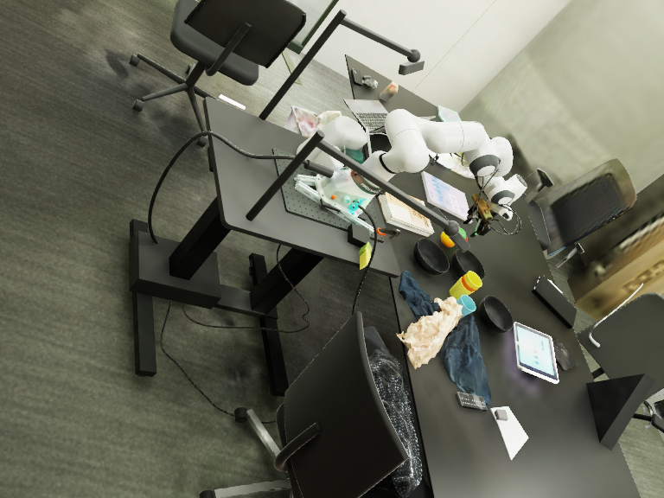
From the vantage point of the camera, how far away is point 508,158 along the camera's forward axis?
103.88 inches

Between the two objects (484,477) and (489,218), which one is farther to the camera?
(489,218)

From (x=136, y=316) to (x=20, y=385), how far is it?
48.8 cm

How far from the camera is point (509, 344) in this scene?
9.618 feet

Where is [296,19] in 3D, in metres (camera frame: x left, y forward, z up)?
(0.162, 3.159, 1.035)

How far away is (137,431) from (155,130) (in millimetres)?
1654

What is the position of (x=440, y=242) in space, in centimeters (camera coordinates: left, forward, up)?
(-48.0, 309.9, 2.9)

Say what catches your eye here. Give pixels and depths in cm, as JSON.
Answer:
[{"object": "dark blue cloth", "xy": [465, 372], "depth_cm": 255.8}, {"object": "chair", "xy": [220, 39], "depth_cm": 328.9}, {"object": "black stand", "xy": [628, 393], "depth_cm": 289.7}, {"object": "white framed tablet", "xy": [537, 342], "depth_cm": 295.9}, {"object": "cream cloth", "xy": [433, 334], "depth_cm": 256.0}]

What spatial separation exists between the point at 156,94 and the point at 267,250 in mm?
978

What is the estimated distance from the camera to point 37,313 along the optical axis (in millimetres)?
2529

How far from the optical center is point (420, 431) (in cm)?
226.7

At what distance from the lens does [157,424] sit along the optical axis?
2552 millimetres

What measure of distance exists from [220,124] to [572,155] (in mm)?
3044

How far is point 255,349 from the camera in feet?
10.060

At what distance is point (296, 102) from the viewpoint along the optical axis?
4.607 metres

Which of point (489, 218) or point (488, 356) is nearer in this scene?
point (488, 356)

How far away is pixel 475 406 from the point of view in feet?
8.208

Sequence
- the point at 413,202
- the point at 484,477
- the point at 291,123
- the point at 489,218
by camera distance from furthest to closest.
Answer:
the point at 291,123 > the point at 489,218 > the point at 484,477 > the point at 413,202
